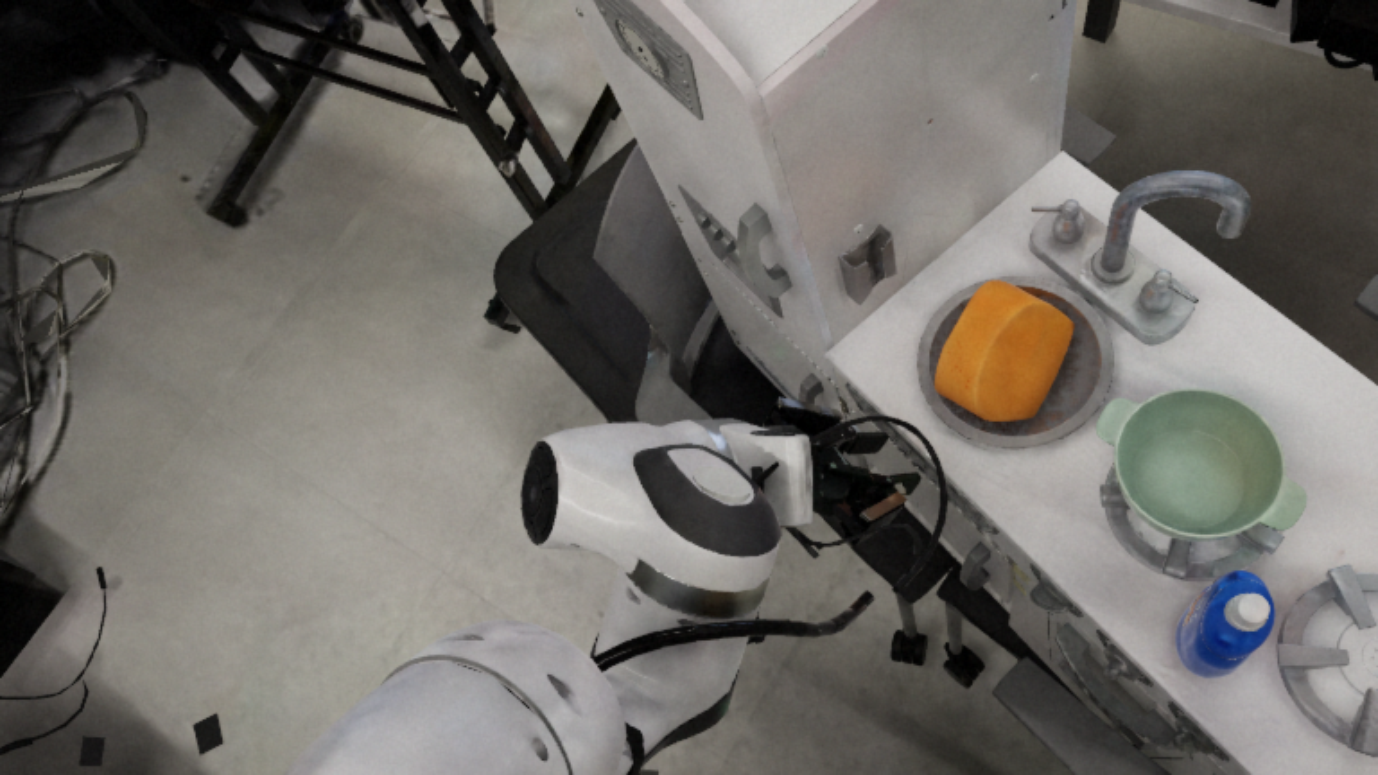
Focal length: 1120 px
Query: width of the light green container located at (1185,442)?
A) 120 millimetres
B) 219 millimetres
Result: A
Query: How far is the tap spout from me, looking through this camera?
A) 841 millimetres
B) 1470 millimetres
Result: A
